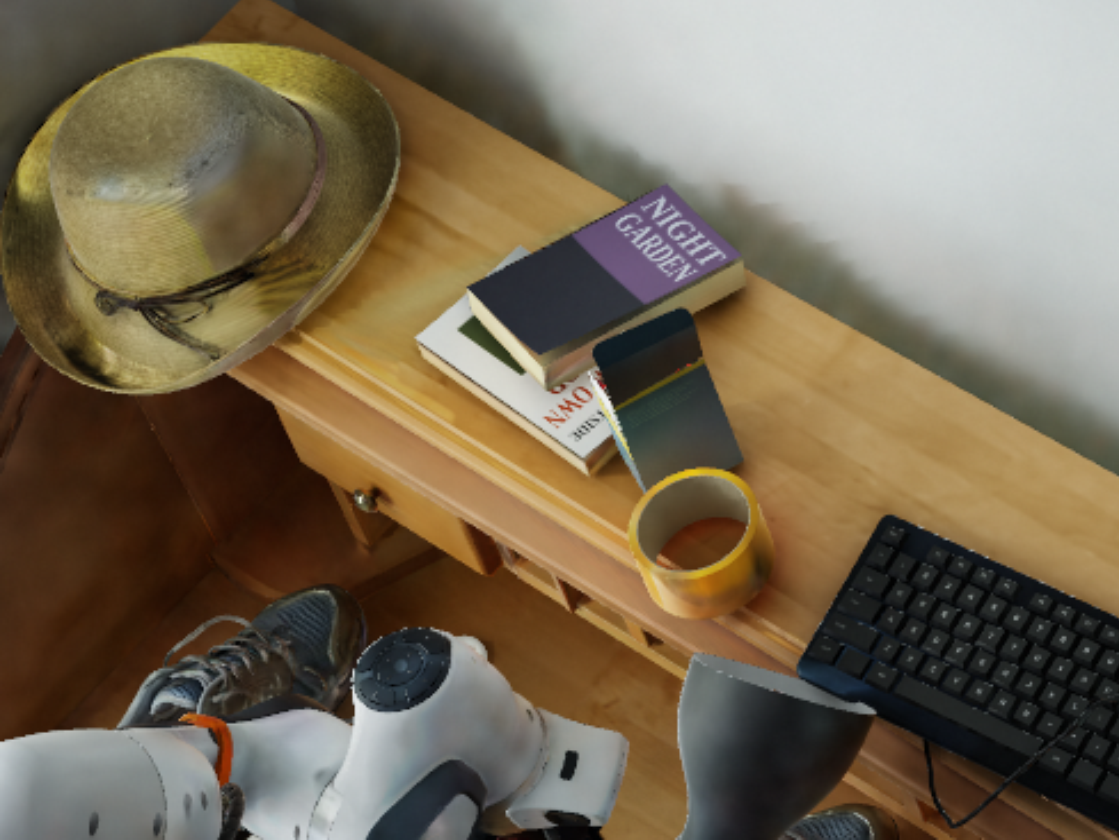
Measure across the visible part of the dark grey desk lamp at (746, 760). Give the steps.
Real size ~ 10.8 cm
Opposite edges: (677, 741), (837, 785)
Size in pixels = sqrt((837 - 677)**2 + (785 - 741)**2) = 166 px
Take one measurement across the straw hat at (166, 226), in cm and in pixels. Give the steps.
Real size ~ 30.8 cm
Opposite edges: (39, 354), (333, 59)
Size in pixels = sqrt((333 - 39)**2 + (354 - 59)**2) = 416 px
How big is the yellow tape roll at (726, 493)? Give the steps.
Real size ~ 10.4 cm
Opposite edges: (673, 473), (729, 613)
Size in pixels = sqrt((729 - 673)**2 + (613 - 473)**2) = 151 px
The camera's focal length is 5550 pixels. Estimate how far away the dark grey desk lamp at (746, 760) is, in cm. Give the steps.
Distance = focal length * real size / size in pixels = 5550 * 10.8 / 166 = 361.1 cm
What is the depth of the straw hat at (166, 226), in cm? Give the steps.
Distance = focal length * real size / size in pixels = 5550 * 30.8 / 416 = 410.9 cm
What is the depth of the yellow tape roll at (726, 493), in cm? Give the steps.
Distance = focal length * real size / size in pixels = 5550 * 10.4 / 151 = 382.3 cm
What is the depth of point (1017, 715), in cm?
362.4
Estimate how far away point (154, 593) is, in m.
4.37
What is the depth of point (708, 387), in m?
3.76
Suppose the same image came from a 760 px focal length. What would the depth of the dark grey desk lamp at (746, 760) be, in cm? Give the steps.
Distance = focal length * real size / size in pixels = 760 * 10.8 / 166 = 49.4 cm
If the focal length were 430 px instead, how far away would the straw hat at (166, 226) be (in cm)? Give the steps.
Distance = focal length * real size / size in pixels = 430 * 30.8 / 416 = 31.8 cm
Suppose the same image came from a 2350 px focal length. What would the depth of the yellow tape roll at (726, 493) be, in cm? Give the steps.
Distance = focal length * real size / size in pixels = 2350 * 10.4 / 151 = 161.9 cm
